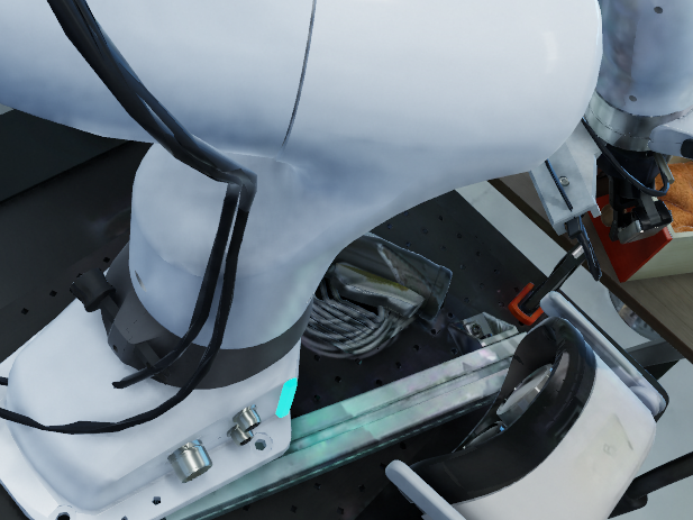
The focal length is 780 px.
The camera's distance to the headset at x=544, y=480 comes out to 48.3 centimetres.
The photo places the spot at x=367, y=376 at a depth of 65.7 centimetres.
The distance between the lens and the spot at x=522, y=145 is 29.8 centimetres.
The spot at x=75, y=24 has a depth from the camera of 16.9 centimetres.
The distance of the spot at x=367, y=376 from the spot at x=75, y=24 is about 51.6 centimetres.
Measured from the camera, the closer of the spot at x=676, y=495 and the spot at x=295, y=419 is the spot at x=295, y=419.
